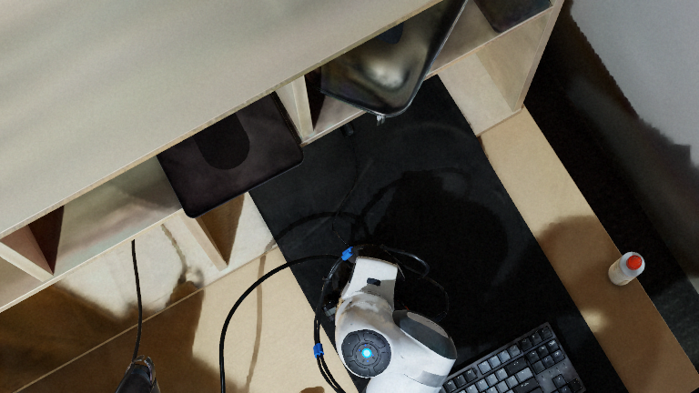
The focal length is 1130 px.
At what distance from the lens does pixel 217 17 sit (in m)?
1.293

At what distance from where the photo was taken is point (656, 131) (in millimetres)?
2450

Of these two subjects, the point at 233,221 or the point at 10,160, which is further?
the point at 233,221

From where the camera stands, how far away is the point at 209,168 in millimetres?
1519

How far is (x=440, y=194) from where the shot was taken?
6.618 ft

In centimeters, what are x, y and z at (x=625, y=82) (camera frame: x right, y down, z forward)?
(60.1, -24.9, 246.6)

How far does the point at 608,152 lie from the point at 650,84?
1.503ft

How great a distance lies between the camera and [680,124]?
231.8cm

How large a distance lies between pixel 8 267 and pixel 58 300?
0.475 m

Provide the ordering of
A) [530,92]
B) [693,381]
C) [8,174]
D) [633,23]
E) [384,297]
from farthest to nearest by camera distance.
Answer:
[530,92]
[633,23]
[693,381]
[384,297]
[8,174]

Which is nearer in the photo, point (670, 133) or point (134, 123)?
point (134, 123)

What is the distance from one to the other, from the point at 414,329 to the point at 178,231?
564mm

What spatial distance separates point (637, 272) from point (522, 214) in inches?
9.23

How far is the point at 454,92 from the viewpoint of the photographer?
80.69 inches

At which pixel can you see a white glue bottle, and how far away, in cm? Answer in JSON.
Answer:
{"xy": [623, 276], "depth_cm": 190.4}

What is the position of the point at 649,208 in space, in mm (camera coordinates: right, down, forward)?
(724, 30, 2734)

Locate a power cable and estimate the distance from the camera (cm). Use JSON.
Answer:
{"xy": [136, 349], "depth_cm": 169.7}

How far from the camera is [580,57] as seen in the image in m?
2.637

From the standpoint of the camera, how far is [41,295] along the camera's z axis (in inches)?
77.69
